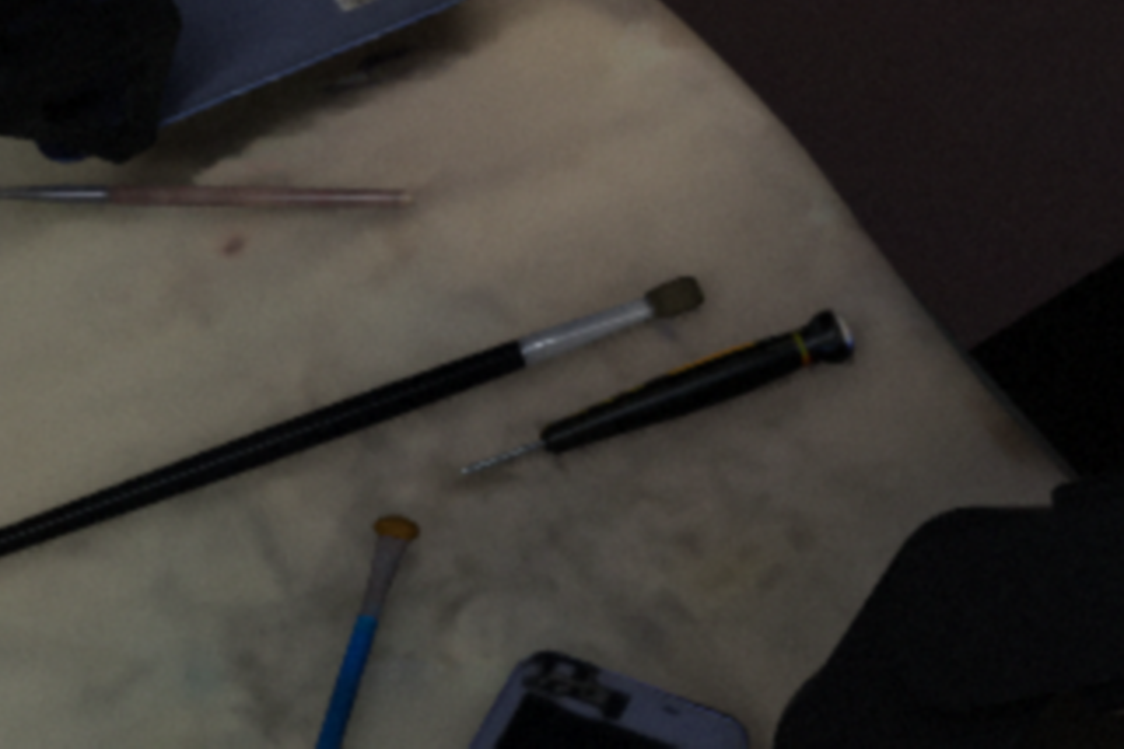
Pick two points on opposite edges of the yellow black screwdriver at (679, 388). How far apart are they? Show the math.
Real size ~ 10.3 cm
Edge pixels: (539, 436), (850, 330)
Size in the image = sqrt((850 - 539)**2 + (436 - 330)**2) = 329 px
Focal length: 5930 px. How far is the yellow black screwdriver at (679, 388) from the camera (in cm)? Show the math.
Depth = focal length * real size / size in the image = 5930 * 10.3 / 329 = 185.7 cm
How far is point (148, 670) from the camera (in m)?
1.815
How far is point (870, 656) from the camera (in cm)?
146.8
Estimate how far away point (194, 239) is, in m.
1.916
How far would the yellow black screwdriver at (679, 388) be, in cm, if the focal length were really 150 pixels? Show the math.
Depth = focal length * real size / size in the image = 150 * 10.3 / 329 = 4.7 cm
